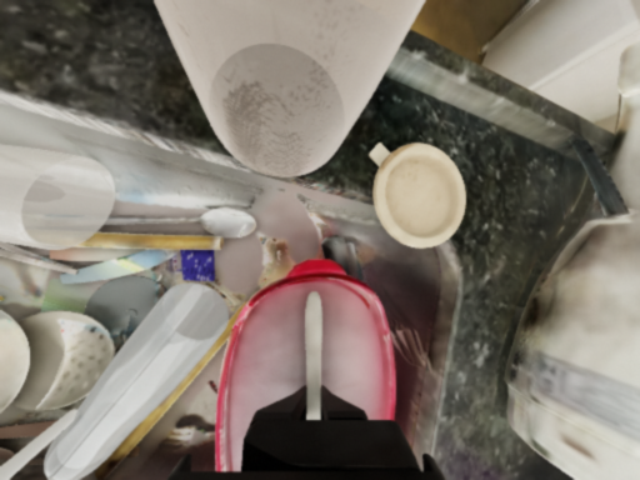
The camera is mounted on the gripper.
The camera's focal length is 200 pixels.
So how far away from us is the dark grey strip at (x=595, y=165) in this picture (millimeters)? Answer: About 160mm.
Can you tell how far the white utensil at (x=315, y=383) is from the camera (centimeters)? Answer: Depth: 15.3cm.
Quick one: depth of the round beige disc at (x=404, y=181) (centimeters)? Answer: Somewhere near 15.1cm.
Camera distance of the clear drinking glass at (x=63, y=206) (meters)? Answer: 0.201m from the camera.
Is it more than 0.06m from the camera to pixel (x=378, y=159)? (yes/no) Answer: yes
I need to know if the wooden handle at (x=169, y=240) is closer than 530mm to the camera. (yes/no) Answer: yes
